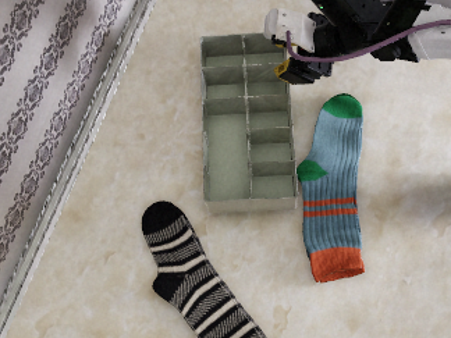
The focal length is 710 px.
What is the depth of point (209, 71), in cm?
128.1
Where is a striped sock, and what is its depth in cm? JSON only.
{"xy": [213, 323], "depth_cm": 116.3}
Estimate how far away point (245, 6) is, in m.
1.398
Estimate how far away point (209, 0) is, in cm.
141.2
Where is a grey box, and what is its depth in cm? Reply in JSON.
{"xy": [233, 70], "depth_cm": 127.7}
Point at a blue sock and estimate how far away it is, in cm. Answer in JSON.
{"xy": [325, 249], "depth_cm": 118.4}
